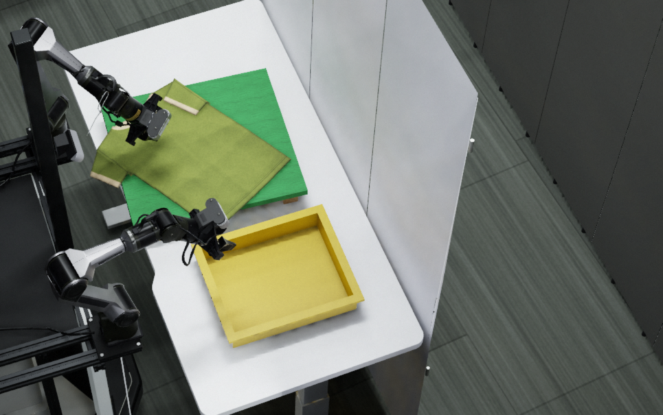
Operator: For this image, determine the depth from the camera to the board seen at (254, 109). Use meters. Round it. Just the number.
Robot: 4.4
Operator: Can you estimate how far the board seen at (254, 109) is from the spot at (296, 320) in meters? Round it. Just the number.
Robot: 0.6
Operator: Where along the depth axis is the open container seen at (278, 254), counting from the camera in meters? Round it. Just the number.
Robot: 4.3
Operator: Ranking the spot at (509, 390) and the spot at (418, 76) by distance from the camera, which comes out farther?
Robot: spot at (509, 390)
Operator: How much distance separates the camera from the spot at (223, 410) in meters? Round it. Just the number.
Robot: 4.0
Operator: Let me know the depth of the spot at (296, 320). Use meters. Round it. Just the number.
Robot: 4.1
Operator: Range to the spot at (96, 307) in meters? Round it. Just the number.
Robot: 3.9
